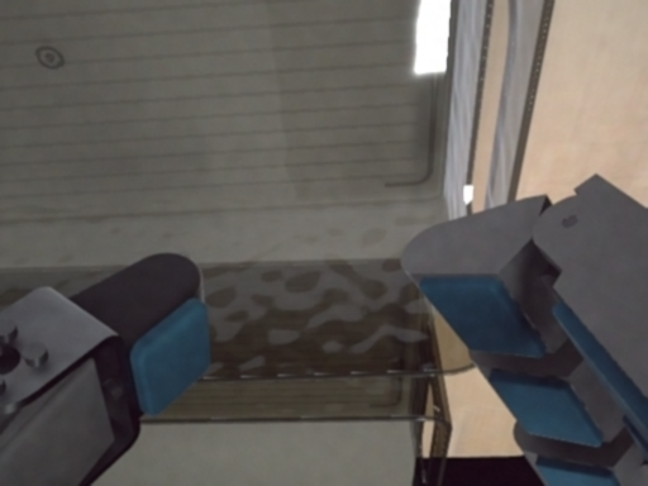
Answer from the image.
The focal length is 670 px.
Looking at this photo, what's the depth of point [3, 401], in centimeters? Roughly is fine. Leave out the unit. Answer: 11
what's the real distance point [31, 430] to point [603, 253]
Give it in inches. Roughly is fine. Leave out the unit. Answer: 4
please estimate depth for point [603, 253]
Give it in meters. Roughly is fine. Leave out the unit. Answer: 0.11
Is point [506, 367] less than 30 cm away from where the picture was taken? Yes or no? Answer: yes
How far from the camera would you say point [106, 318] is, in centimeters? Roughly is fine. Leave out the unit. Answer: 13
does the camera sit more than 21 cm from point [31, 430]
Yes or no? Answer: no
